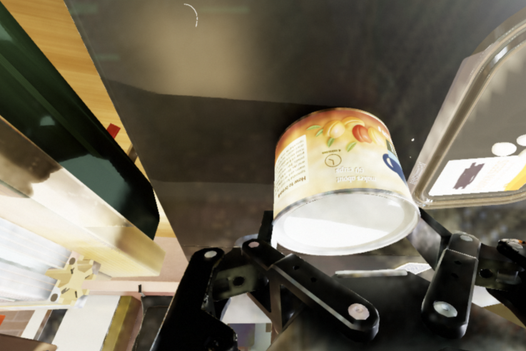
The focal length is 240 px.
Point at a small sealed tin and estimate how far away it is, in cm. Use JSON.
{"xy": [308, 168], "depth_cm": 12.7}
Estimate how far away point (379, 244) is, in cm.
17.1
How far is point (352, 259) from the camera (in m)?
0.39
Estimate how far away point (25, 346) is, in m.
0.21
